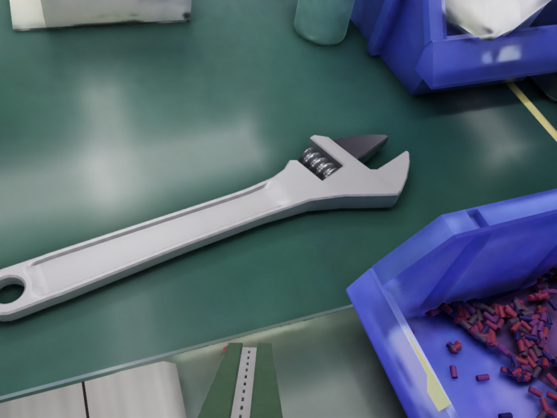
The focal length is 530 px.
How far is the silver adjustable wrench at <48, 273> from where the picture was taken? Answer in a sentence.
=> From where the picture was taken, the silver adjustable wrench at <48, 273> is about 30 cm away.
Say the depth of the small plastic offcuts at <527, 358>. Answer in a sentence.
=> The z-distance from the camera to the small plastic offcuts at <527, 358> is 31 cm.
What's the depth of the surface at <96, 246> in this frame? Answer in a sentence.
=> The image puts the surface at <96, 246> at a depth of 31 cm.
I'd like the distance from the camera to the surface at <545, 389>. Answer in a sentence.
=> The distance from the camera to the surface at <545, 389> is 31 cm.
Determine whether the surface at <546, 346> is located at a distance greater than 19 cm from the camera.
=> yes
